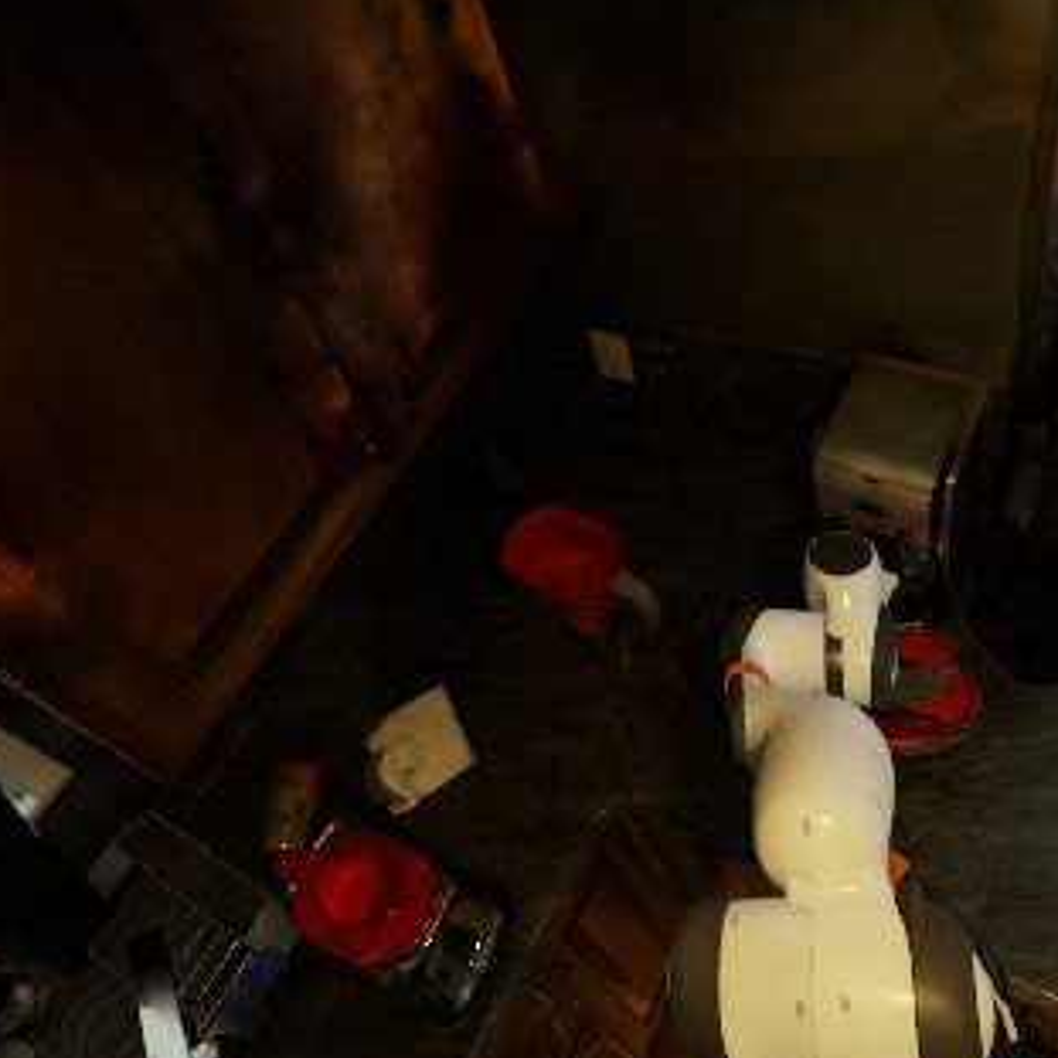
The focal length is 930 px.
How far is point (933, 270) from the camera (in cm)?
121.3
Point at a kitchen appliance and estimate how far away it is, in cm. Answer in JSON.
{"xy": [474, 923], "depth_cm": 118.9}
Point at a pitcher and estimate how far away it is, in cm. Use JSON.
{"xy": [583, 552], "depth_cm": 145.2}
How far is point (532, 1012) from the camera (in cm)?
132.6
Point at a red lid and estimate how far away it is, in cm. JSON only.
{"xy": [379, 889], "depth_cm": 115.3}
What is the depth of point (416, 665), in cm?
158.7
